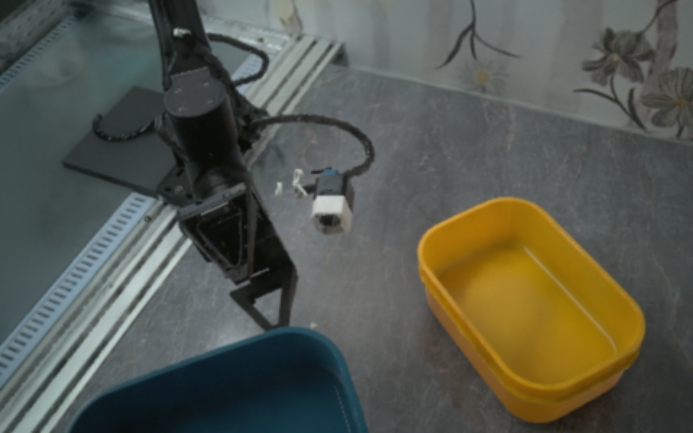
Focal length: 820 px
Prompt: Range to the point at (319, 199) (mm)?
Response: 744

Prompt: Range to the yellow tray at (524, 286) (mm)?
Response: 955

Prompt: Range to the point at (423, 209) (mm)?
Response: 1087

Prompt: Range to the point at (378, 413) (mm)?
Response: 890

